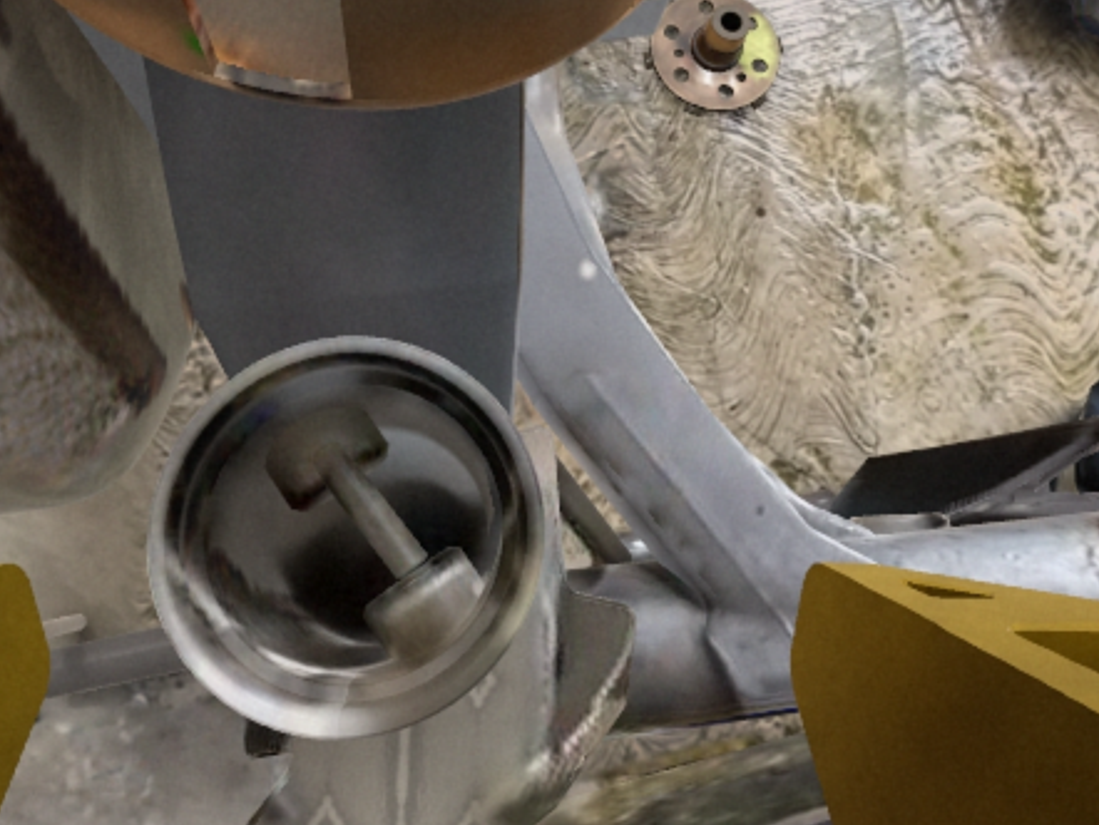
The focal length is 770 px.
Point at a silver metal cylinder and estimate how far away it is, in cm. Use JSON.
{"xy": [319, 523], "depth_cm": 17.5}
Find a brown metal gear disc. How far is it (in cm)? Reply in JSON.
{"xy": [729, 31], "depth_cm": 54.4}
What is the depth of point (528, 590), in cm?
10.6
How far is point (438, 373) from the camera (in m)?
0.110
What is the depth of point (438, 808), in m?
0.173
